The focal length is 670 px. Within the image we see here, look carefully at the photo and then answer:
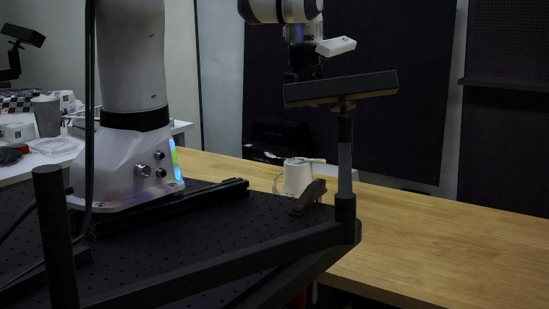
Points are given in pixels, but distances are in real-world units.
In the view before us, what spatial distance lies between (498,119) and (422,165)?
292mm

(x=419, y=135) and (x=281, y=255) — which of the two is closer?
(x=281, y=255)

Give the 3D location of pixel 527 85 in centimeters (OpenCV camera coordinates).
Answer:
(76.4, -20.7, 201.6)

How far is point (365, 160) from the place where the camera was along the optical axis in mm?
2409

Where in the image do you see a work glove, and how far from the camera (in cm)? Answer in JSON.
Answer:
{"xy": [15, 153], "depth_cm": 204.8}

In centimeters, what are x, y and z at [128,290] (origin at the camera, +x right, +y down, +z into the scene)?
(-14.2, 13.3, 65.1)

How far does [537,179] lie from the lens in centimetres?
212.0

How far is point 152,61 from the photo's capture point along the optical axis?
108.9 cm

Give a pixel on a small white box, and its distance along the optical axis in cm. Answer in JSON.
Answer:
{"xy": [24, 132], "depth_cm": 224.7}

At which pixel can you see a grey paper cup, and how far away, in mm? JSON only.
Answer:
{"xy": [45, 103], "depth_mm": 2223}

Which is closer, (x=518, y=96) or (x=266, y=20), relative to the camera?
(x=266, y=20)

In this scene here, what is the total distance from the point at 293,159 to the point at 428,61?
30.50 inches

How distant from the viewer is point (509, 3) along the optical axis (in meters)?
2.040

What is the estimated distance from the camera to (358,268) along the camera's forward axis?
4.482ft

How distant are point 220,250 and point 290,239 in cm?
28.0

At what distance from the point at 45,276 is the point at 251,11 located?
0.748 metres

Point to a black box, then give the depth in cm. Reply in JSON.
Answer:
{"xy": [287, 129], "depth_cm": 246.7}

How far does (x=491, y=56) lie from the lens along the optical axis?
6.928ft

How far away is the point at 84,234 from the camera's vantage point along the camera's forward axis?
39.61 inches

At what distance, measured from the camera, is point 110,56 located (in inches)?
42.09

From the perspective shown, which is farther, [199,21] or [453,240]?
[199,21]
